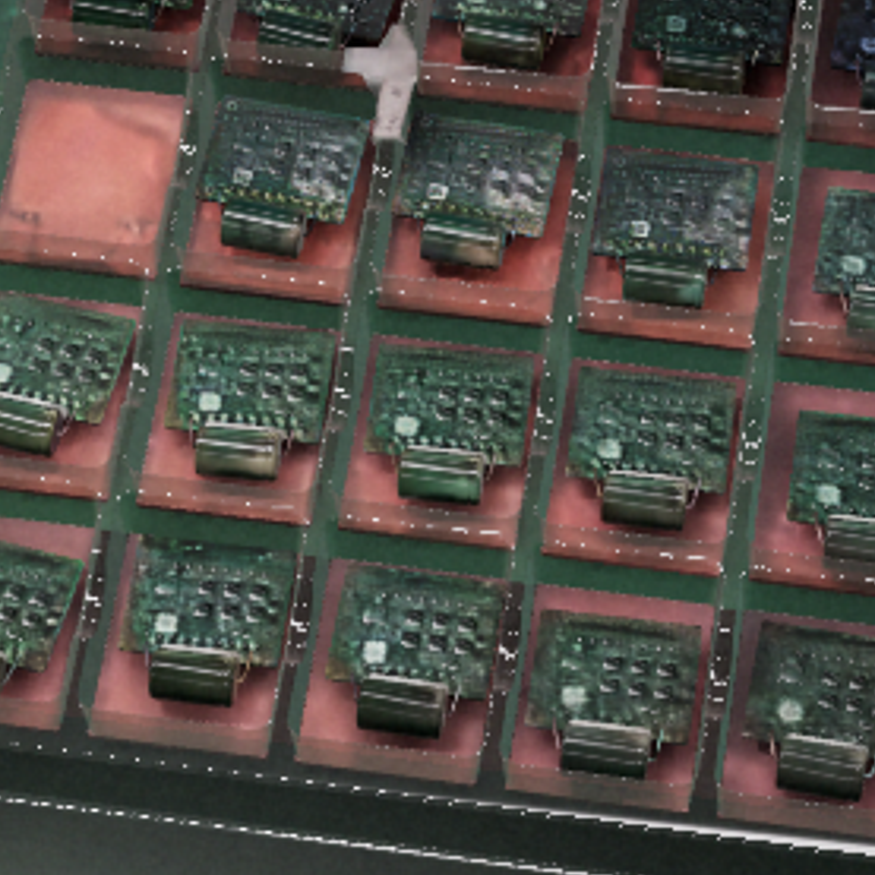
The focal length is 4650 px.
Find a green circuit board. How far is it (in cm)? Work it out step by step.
Position in the image: (289, 162)
Edges: (205, 158), (350, 198)
Apparent size = sqrt((350 - 205)**2 + (198 - 158)**2) = 150 px
Actual size ~ 5.2 cm
Distance from the camera = focal length * actual size / apparent size = 4650 * 5.2 / 150 = 161.2 cm
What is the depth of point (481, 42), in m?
1.581
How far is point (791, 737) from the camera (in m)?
1.446
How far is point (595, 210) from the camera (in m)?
1.563
